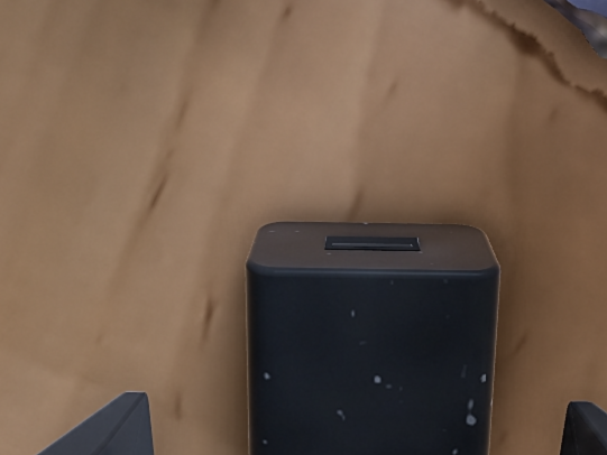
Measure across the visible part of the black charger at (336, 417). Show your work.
Real size ≈ 3.2 cm
Endpoints: (248, 416), (491, 420)
Size in the image = √((491 − 248)² + (420 − 416)²) = 243 px
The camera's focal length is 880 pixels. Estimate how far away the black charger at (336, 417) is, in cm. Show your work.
Distance = focal length × real size / size in the image = 880 × 3.2 / 243 = 11.6 cm
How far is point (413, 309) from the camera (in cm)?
11.0
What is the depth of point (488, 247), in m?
0.118
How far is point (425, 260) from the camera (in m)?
0.112
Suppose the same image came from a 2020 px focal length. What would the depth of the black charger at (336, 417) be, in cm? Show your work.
Distance = focal length × real size / size in the image = 2020 × 3.2 / 243 = 26.6 cm
